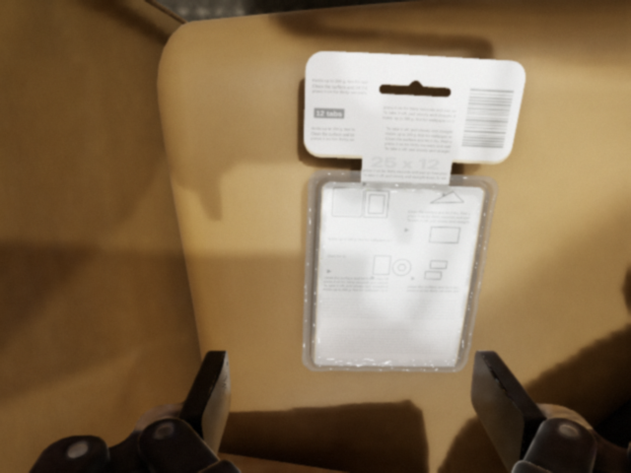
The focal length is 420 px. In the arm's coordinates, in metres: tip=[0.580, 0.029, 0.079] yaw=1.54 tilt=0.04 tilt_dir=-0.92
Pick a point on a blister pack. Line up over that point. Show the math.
Blister pack: pixel (397, 263)
Spot straight below the gripper: (342, 288)
Gap right in the picture ≈ 0.029 m
Gap up in the picture ≈ 0.015 m
Picture right, in the arm's axes = (cos(yaw), sin(yaw)) = (cos(1.54), sin(1.54)) = (0.031, 1.000)
Picture up, in the arm's axes = (-sin(yaw), cos(yaw)) = (-1.000, 0.031)
Move = gap right * picture right + gap up * picture up = 0.029 * (0.031, 1.000) + 0.015 * (-1.000, 0.031) = (-0.014, 0.029) m
Goal = tip + move = (0.580, 0.029) + (-0.014, 0.029) = (0.566, 0.058) m
Length of the move = sqrt((-0.014)^2 + 0.029^2) = 0.032 m
Lined up already (within 0.02 m)? 0.032 >= 0.02, so no
